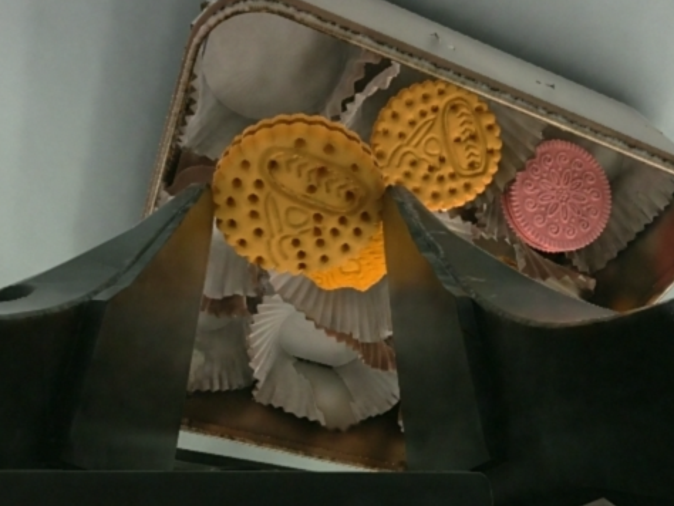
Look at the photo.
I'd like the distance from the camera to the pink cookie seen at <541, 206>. around 216 mm
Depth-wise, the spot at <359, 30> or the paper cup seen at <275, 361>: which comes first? the spot at <359, 30>
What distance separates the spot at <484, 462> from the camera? around 72 mm
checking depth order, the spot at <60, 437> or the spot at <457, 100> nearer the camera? the spot at <60, 437>
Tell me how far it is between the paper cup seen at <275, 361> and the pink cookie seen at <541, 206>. around 155 mm
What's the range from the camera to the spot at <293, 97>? around 216 mm
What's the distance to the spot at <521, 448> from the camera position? around 65 mm
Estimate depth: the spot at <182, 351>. around 125 mm
